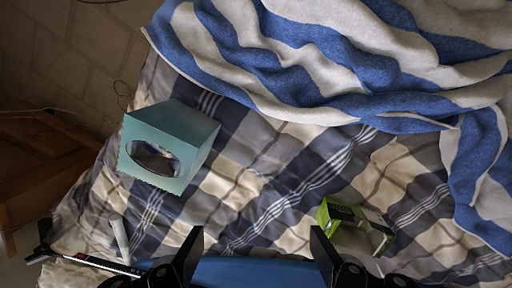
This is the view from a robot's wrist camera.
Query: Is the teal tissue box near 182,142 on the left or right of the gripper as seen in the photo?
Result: left
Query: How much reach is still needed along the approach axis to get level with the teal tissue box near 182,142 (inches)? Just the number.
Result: 3.9
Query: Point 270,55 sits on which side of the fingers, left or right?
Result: right
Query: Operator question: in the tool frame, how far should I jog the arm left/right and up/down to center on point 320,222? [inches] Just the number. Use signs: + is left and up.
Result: (-6.2, -5.7)
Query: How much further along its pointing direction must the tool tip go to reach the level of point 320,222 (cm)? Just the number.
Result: 23.6
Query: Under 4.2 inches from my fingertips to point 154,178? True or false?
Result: False.
